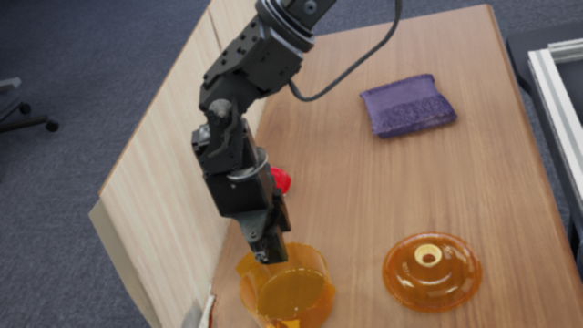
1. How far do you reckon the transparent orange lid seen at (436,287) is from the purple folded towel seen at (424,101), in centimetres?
~26.9 cm.
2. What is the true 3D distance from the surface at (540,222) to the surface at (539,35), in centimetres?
~36.2 cm.
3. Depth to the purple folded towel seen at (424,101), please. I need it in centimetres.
~62.8 cm.
